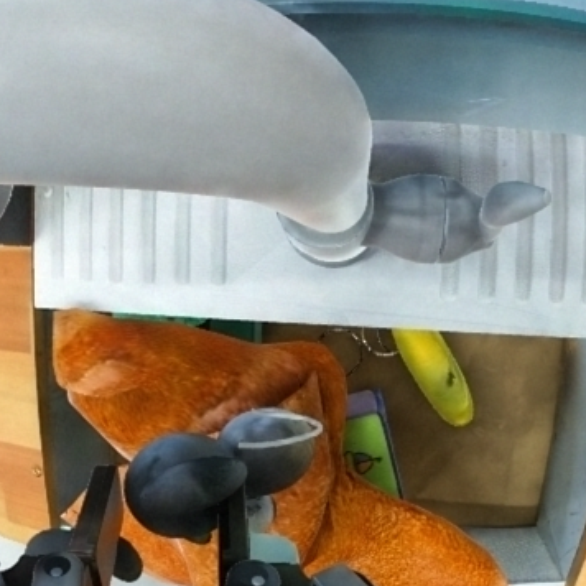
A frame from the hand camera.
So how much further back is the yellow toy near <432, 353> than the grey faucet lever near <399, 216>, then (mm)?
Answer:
Around 124 mm.
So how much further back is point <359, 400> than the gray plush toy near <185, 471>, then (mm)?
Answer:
Around 173 mm.
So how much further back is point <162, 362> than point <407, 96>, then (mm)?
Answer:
Around 97 mm.
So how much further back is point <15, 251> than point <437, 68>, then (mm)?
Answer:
Around 149 mm.
